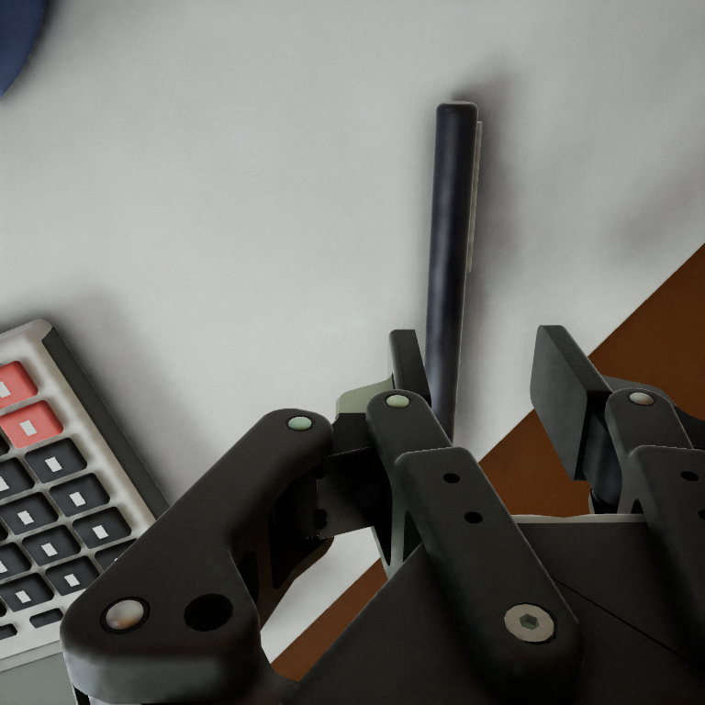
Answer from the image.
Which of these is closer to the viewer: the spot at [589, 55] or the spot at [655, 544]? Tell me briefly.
Should be the spot at [655, 544].
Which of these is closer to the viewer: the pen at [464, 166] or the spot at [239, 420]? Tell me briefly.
Should be the pen at [464, 166].
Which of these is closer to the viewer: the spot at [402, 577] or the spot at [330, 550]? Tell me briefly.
Should be the spot at [402, 577].
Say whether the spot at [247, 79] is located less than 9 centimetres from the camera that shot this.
no
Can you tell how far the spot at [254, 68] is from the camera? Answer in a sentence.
The depth is 16.0 centimetres.
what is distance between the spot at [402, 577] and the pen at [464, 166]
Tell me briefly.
Approximately 10.4 centimetres.
